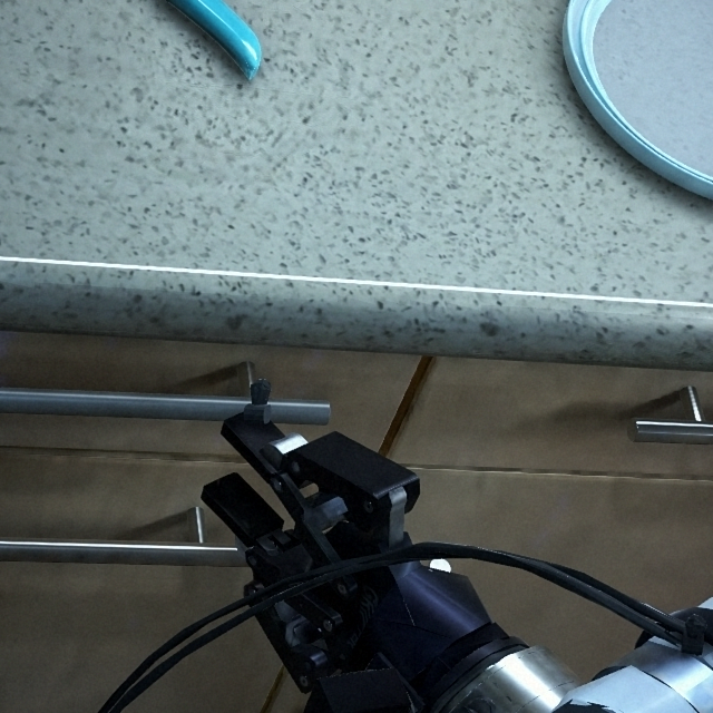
Of the two, the surface at (87, 563) and the surface at (685, 634), the one nearest the camera is the surface at (685, 634).
In this image, the depth of the teal knife @ (240, 42) is roughly 1.3 m.
Looking through the camera, the surface at (439, 397) is about 1.3 m away.
The estimated depth of the surface at (67, 437) from the camera is 1.3 m.
The distance separating the surface at (87, 563) and the teal knife @ (240, 42) is roughly 0.3 m.
In this image, the depth of the surface at (601, 377) is roughly 1.3 m.
